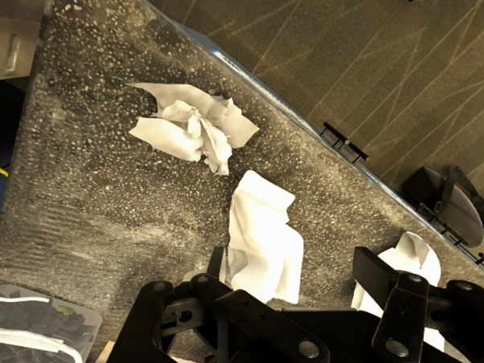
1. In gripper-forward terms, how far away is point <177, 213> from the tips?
116 mm.
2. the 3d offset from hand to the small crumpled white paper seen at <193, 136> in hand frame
Left: 67 mm, up: 80 mm, forward: 23 mm.
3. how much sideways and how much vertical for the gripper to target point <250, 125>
Left: 24 mm, up: 90 mm.
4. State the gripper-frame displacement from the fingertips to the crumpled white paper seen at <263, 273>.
Left: 8 mm, down: 62 mm, forward: 72 mm.
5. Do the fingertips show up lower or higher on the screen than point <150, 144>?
Lower.
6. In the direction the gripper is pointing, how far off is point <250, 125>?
51 mm.
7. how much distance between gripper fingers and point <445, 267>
330 mm.
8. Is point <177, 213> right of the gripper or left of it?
Left.
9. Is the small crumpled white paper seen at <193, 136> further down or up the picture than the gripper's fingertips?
Up.
